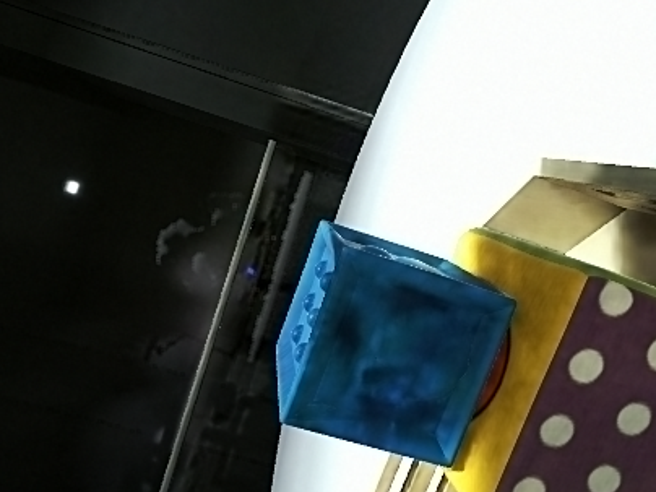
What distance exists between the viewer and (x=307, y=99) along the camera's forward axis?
1.147 m

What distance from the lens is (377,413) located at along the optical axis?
0.471ft

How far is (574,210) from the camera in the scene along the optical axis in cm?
23.1

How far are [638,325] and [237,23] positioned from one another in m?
1.113

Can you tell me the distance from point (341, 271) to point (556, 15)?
12.79 inches

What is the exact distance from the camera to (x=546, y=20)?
0.365 metres

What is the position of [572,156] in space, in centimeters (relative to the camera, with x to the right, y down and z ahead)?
(14.1, -5.2, 28.6)

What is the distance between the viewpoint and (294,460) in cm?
69.0

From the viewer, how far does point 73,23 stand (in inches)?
41.29

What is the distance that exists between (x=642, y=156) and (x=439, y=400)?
17.0cm

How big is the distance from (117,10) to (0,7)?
26.6 centimetres

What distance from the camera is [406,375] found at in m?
0.140

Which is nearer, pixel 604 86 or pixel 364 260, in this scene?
pixel 364 260

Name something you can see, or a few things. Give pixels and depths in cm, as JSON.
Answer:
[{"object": "blue cube", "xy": [419, 349], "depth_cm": 13.8}]

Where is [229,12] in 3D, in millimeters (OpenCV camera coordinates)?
(-225, -530, 1065)

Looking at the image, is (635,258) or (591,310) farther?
(635,258)

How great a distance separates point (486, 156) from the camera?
0.393 metres
